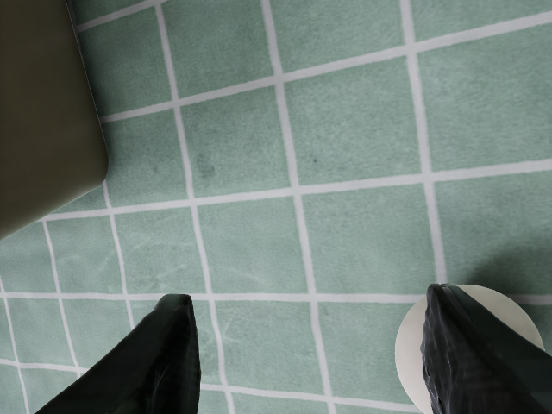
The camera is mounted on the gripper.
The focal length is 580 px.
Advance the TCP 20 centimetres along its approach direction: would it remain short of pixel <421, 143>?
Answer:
no
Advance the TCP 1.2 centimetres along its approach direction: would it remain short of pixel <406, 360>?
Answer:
yes
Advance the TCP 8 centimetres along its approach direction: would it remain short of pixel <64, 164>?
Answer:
yes
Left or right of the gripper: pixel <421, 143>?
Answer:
right
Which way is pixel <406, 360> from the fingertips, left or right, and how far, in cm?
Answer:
2.7 centimetres to the right
